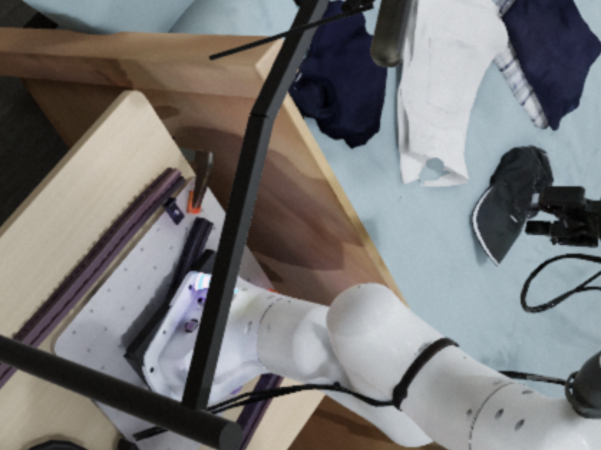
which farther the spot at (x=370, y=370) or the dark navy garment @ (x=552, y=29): The dark navy garment @ (x=552, y=29).
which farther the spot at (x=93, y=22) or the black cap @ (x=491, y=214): The black cap @ (x=491, y=214).
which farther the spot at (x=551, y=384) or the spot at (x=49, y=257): The spot at (x=551, y=384).
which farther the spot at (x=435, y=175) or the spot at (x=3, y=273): The spot at (x=435, y=175).
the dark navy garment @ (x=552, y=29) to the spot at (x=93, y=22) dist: 0.97 metres.
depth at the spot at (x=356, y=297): 1.50 metres.
